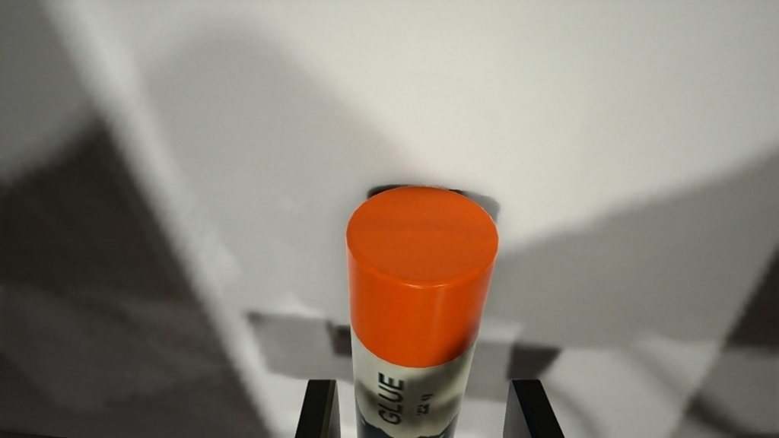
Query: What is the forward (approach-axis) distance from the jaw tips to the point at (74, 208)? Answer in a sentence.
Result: The remaining forward travel before the fingers are even with the point at (74, 208) is 10 millimeters.
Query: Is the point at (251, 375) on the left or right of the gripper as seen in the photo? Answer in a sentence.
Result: With the gripper as reference, the point at (251, 375) sits to the left.
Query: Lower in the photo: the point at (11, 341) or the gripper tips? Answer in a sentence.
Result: In the photo, the gripper tips appear lower than the point at (11, 341).
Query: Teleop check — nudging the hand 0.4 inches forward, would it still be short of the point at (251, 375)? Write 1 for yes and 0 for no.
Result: 1
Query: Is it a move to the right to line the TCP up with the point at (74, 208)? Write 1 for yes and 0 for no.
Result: 0
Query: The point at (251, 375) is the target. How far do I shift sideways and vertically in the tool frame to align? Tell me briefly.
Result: It's 51 millimeters to the left and 13 millimeters down.
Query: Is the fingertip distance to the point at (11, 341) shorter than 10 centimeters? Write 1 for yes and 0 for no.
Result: 0
